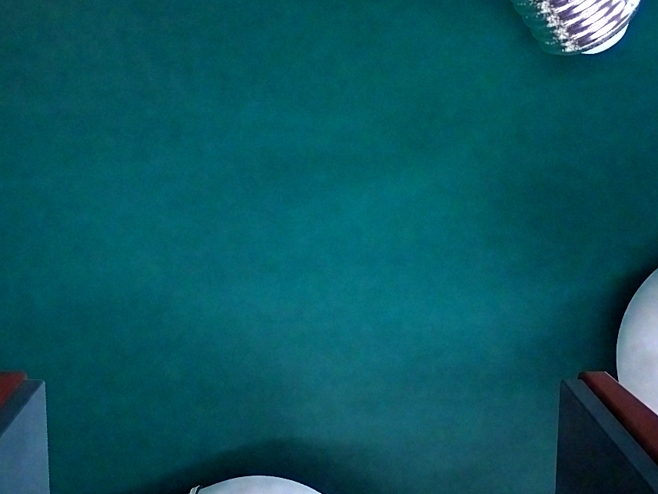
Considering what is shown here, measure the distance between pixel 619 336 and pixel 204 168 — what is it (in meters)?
0.119

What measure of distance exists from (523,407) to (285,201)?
0.100 meters

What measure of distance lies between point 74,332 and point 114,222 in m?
0.032

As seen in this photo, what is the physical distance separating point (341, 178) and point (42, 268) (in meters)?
0.079

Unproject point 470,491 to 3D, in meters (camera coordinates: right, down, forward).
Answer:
(0.043, 0.074, 0.300)

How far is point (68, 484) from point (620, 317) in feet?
0.538

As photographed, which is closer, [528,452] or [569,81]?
[569,81]

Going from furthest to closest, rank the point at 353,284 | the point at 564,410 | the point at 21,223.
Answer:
the point at 353,284 → the point at 21,223 → the point at 564,410

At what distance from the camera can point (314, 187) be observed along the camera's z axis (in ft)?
0.816

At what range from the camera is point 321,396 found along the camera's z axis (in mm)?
275

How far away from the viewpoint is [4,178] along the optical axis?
230 mm

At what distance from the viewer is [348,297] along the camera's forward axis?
26.4cm

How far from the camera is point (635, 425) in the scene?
12.6 centimetres

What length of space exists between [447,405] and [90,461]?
4.03 inches

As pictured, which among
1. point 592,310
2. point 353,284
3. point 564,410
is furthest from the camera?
point 592,310

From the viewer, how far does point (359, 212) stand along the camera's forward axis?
0.834 ft

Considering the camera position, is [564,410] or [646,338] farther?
[646,338]

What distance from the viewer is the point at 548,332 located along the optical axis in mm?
283

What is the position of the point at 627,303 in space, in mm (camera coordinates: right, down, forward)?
(86, 16, 285)

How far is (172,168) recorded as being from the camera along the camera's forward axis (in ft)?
0.782

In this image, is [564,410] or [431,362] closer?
[564,410]

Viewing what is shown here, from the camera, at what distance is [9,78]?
0.221 m

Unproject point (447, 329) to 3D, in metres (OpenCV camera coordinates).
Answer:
(0.033, 0.023, 0.275)
